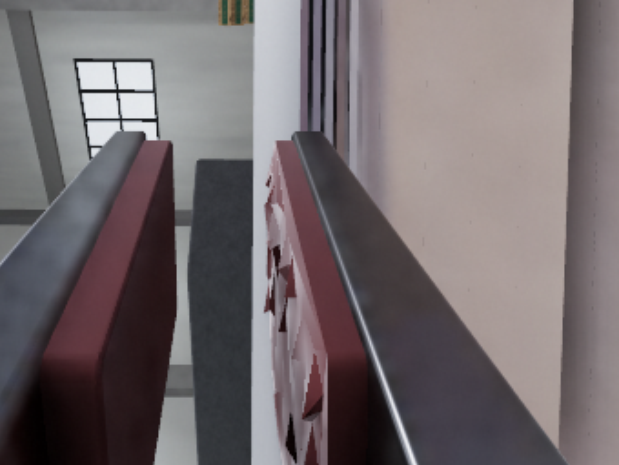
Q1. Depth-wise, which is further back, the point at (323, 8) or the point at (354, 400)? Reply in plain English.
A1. The point at (323, 8) is more distant.

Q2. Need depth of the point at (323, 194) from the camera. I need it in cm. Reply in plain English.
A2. Roughly 5.4 cm from the viewpoint.

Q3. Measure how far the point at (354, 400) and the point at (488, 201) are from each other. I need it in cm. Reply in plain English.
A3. Estimated: 8.5 cm.

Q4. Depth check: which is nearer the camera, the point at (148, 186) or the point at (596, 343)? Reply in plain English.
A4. the point at (148, 186)

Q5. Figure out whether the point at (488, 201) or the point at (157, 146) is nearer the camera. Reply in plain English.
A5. It looks like the point at (157, 146) is nearer.

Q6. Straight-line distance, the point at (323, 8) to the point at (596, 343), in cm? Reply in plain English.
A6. Around 7.7 cm.

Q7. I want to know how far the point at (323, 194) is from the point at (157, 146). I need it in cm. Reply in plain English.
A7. Just about 2.2 cm.

